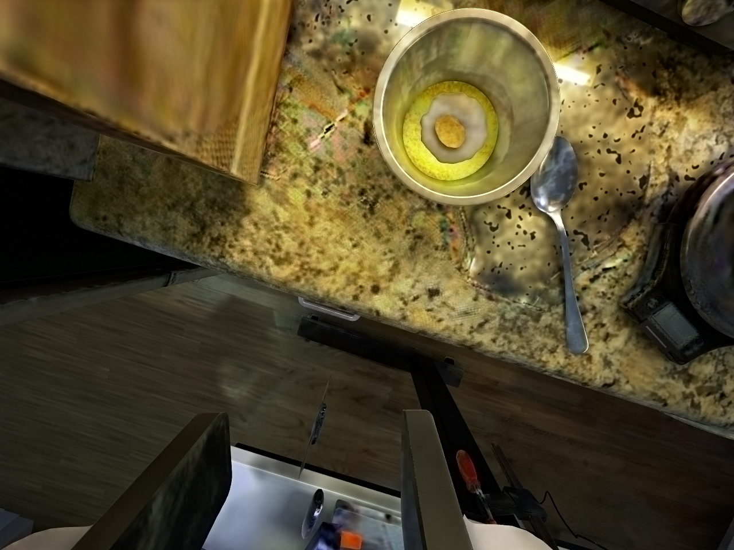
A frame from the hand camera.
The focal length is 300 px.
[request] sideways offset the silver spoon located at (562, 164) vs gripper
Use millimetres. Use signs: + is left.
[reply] -185
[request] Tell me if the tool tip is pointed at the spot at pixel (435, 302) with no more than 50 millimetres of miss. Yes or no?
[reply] no
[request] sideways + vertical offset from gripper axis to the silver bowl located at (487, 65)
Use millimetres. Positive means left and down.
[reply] -111, -191
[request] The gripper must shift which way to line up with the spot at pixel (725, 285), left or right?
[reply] right
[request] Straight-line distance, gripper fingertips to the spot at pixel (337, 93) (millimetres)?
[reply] 285
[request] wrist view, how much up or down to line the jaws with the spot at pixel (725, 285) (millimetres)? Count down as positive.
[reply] -12
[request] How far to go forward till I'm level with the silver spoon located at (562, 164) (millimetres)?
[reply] 206
